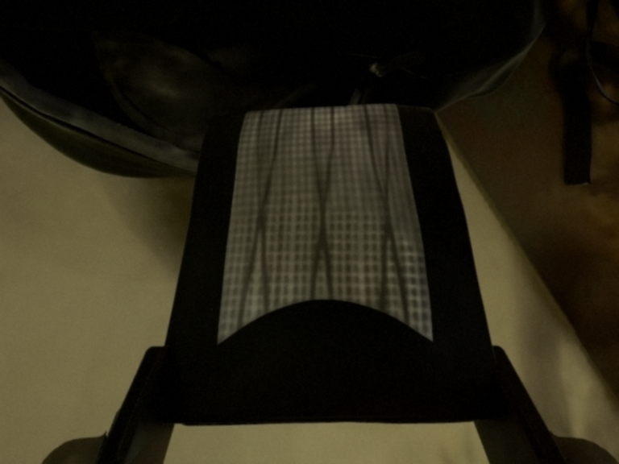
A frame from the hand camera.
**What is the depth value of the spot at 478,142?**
about 460 millimetres

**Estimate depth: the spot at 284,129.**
about 154 millimetres

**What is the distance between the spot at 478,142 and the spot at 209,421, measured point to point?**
about 430 millimetres

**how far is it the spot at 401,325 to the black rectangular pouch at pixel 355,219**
about 34 millimetres

